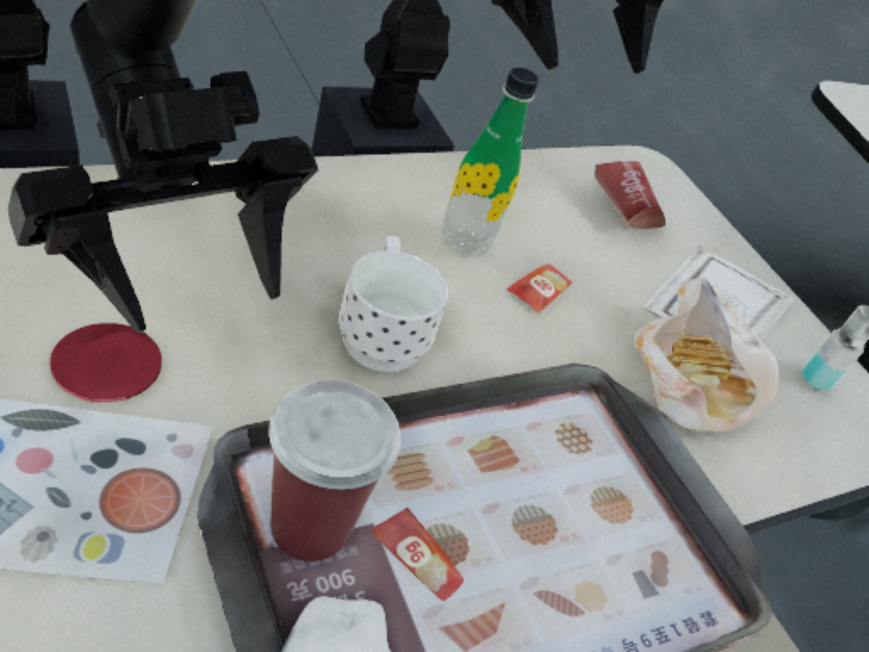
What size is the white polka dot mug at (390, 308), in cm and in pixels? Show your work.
True size: about 11.2 cm
Endpoints: (371, 368), (409, 254)
Size in pixels = sqrt((409 - 371)^2 + (368 - 254)^2) = 120 px
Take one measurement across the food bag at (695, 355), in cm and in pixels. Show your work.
True size: about 13.5 cm
Endpoints: (664, 317), (748, 422)
Size in pixels = sqrt((748 - 664)^2 + (422 - 317)^2) = 134 px
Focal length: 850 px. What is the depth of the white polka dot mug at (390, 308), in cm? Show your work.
Depth = focal length * true size / size in pixels = 850 * 11.2 / 120 = 79.3 cm
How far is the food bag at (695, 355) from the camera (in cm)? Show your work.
Depth = focal length * true size / size in pixels = 850 * 13.5 / 134 = 85.6 cm
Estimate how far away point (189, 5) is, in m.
0.48
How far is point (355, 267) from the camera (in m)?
0.77
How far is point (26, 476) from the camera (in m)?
0.63
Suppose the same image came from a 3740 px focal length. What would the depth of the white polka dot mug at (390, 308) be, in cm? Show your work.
Depth = focal length * true size / size in pixels = 3740 * 11.2 / 120 = 349.1 cm
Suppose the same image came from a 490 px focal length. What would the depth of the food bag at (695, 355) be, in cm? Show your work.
Depth = focal length * true size / size in pixels = 490 * 13.5 / 134 = 49.4 cm
